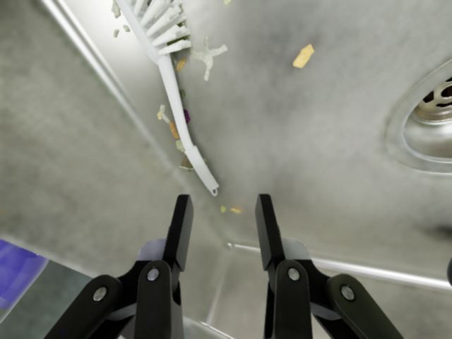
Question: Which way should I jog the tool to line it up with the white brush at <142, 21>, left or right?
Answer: left

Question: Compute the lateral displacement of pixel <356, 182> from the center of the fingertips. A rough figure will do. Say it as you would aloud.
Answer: fifteen centimetres right

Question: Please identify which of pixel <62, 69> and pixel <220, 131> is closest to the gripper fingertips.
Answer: pixel <220, 131>

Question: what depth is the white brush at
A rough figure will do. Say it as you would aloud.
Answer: twelve centimetres

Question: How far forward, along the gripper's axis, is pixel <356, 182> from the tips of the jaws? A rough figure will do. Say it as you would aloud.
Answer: six centimetres

